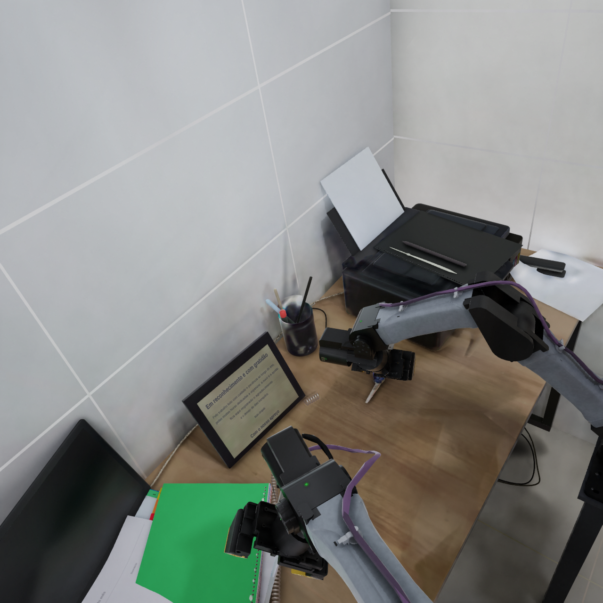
Give the depth of the white paper near (361, 182) relative to the camera. [m] 1.34 m.
Would a 0.4 m slot accommodate the black framed plaque near (240, 403) widthwise? Reply YES or NO. YES.
depth from camera for the black printer near (360, 276)
[m] 1.24 m.
Which object lies further away from the lens, the black framed plaque near (240, 403) or the black folder cover near (476, 256)? The black folder cover.
Can you tell how far the black stapler near (542, 265) is from the camera, in m? 1.33 m.
